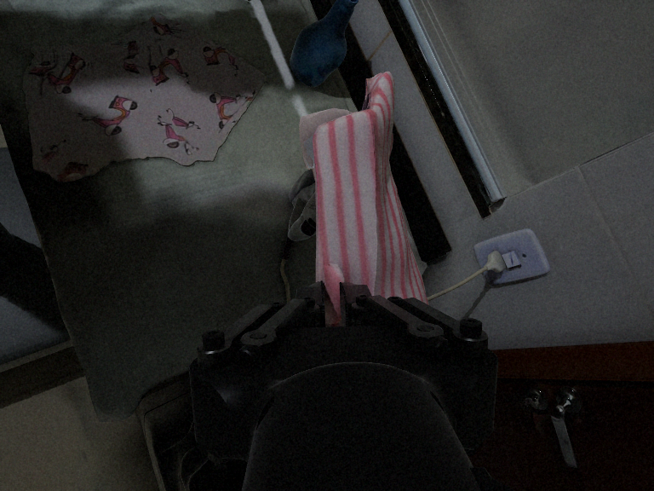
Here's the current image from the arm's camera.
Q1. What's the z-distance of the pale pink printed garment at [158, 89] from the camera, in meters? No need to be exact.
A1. That's 0.66 m.

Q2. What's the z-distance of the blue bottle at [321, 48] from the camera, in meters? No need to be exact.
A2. That's 0.72 m.

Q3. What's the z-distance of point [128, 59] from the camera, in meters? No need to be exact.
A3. That's 0.65 m.

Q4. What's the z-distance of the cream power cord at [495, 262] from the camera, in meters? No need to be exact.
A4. That's 0.66 m.

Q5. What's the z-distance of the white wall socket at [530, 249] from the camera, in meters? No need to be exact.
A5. That's 0.62 m.

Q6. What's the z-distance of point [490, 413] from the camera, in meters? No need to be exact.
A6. That's 0.12 m.

